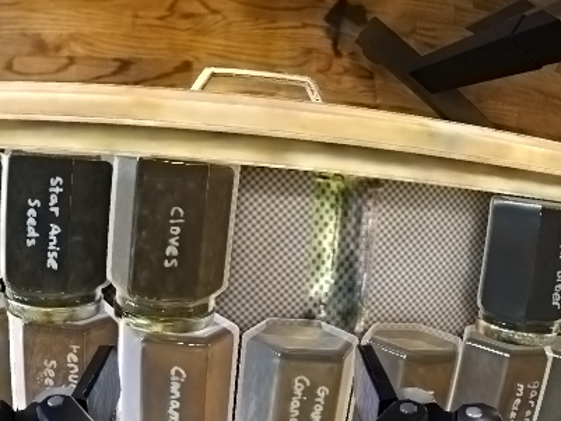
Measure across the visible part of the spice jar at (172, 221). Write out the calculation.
True span ~ 9.0 cm
Opposite edges: (165, 317), (177, 158)
Span in pixels = sqrt((177 - 165)**2 + (317 - 158)**2) = 159 px
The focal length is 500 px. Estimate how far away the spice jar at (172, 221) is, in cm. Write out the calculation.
Depth = focal length * true span / span in pixels = 500 * 9.0 / 159 = 28.3 cm
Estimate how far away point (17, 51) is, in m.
1.024
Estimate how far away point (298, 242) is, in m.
0.348
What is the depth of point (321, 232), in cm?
34.9
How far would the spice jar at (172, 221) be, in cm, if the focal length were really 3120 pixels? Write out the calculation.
Depth = focal length * true span / span in pixels = 3120 * 9.0 / 159 = 176.6 cm
